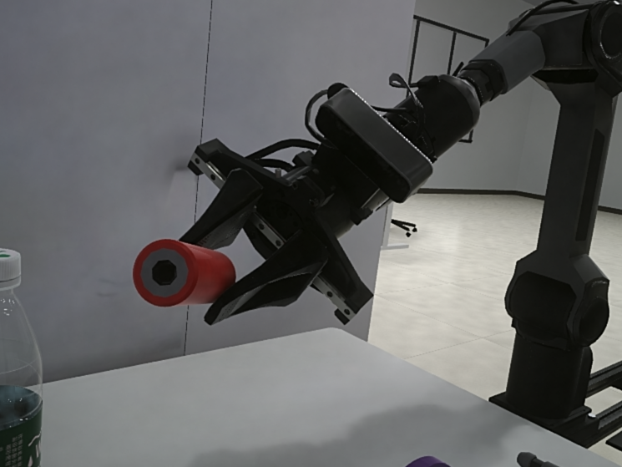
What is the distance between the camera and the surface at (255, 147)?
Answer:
0.751 meters
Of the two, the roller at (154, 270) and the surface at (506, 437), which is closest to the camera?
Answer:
the roller at (154, 270)
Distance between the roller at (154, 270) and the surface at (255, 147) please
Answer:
0.508 meters
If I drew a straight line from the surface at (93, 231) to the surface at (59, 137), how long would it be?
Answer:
0.103 meters
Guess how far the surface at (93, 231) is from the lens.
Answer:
0.610 meters
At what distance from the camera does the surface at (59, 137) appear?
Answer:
0.563 meters
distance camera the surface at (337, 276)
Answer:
0.365 meters
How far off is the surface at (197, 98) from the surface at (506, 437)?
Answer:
0.485 meters
